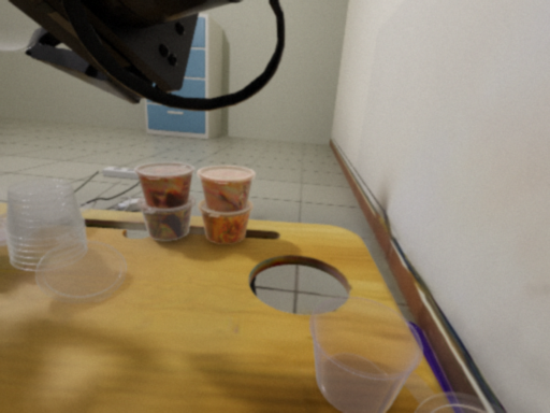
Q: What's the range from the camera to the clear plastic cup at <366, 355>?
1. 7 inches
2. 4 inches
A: 1. 7 inches
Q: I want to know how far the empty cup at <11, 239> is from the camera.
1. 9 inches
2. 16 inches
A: 1. 9 inches
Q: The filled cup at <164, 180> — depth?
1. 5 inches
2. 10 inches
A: 2. 10 inches
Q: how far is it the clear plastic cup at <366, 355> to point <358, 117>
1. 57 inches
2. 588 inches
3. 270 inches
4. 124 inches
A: 1. 57 inches
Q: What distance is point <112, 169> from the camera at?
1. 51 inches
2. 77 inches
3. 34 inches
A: 1. 51 inches
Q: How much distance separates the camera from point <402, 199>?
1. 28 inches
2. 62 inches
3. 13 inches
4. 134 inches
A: 1. 28 inches
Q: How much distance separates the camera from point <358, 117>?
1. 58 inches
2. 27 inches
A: 1. 58 inches
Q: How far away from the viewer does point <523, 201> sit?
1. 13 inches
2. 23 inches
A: 1. 13 inches
